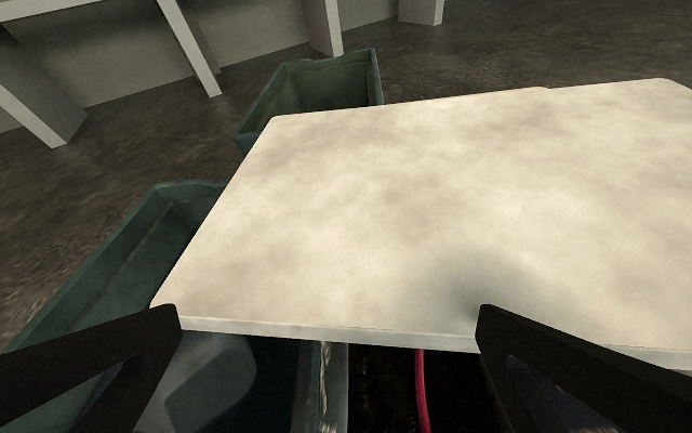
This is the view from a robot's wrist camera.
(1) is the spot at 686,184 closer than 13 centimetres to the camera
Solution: no
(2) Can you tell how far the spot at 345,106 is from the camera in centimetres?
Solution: The spot at 345,106 sits about 110.8 centimetres away.
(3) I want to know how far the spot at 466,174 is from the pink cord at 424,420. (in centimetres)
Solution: Approximately 55.2 centimetres.
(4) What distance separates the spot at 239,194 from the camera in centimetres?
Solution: It's about 27.9 centimetres away.
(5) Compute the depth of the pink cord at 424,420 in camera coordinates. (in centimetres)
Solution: It's about 51.2 centimetres away.
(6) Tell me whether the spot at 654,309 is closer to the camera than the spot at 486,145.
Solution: yes
